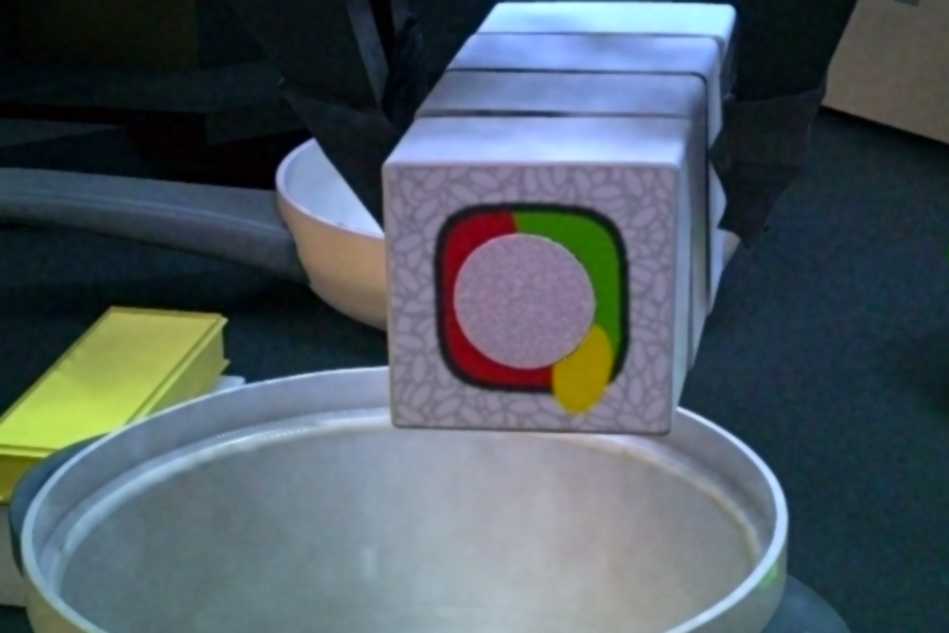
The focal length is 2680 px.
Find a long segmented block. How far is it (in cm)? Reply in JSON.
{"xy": [545, 271], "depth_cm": 33.1}
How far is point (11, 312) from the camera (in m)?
0.655
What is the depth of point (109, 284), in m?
0.673
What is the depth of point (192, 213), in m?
0.631
